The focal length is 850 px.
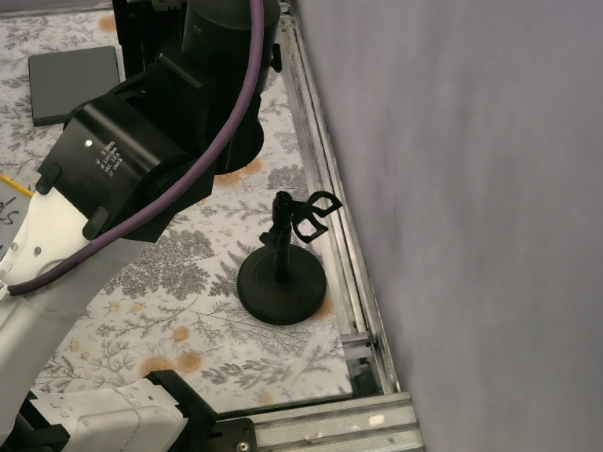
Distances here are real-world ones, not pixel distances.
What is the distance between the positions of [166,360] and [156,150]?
57.1 cm

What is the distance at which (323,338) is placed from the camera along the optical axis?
1.053m

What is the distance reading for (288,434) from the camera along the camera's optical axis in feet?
3.237

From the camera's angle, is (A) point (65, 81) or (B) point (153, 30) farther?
(A) point (65, 81)

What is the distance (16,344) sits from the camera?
1.711ft

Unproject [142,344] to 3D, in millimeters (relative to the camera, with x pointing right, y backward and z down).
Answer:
(-195, -1038, 146)

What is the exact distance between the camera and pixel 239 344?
1.044 metres

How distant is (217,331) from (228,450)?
0.159 m

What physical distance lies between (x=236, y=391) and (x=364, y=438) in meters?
0.161

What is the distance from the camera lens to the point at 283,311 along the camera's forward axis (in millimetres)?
1051

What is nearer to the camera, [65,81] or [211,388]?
[211,388]

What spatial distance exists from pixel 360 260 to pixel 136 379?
1.154 feet

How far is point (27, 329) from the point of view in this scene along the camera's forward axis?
520mm

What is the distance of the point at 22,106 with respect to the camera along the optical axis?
4.075 ft

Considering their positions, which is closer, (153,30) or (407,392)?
(153,30)

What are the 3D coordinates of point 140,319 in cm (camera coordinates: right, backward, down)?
(-20.2, -105.7, 11.7)

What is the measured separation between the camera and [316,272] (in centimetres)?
108.4
